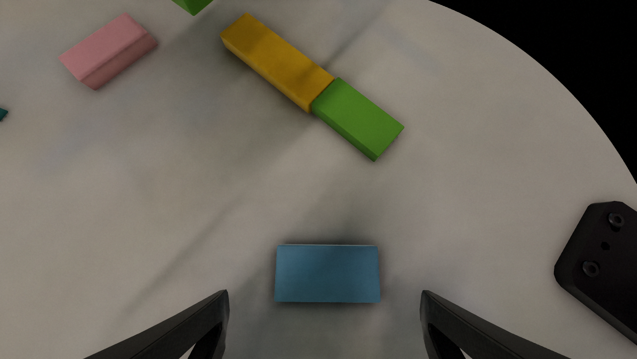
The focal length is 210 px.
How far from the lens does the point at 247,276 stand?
136 millimetres

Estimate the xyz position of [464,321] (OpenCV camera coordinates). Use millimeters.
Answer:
(46, 44, 65)

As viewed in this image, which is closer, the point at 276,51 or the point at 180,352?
the point at 180,352

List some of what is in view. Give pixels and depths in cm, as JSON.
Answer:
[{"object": "light blue block", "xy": [350, 265], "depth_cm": 12.6}, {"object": "green block", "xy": [355, 127], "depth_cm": 14.7}, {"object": "orange block", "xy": [290, 66], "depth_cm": 15.9}, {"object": "pink block", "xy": [115, 51], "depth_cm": 16.2}]

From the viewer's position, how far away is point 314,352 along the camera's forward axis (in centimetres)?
12.6

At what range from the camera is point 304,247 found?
0.420ft

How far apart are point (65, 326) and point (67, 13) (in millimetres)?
256

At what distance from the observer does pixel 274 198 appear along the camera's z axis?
0.148 m

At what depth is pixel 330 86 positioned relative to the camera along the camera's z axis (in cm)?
15.5

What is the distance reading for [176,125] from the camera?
161 mm

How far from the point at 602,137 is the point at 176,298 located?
12.90 inches

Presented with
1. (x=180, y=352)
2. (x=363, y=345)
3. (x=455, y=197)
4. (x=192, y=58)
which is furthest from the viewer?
(x=192, y=58)

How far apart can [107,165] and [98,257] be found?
0.065m

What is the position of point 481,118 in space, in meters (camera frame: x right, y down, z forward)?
(0.128, -0.047, 0.163)

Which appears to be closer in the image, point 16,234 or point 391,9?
point 16,234

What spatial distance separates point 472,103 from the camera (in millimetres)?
166

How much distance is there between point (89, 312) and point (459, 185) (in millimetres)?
258

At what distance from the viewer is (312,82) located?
15.6cm
